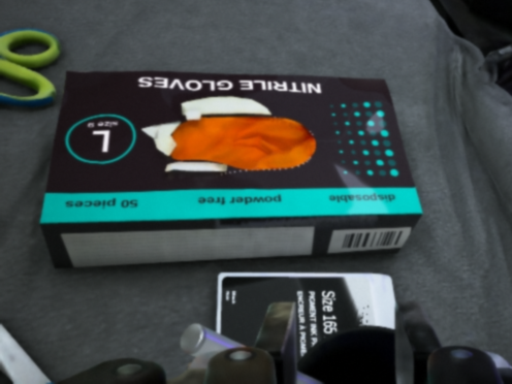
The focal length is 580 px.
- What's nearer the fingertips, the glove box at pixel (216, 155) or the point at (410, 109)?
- The glove box at pixel (216, 155)
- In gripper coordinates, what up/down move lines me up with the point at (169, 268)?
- Down by 3.7 centimetres
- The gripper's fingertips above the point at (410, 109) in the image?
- No
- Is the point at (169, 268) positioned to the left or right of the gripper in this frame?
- Left
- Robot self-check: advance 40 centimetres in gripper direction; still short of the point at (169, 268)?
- No
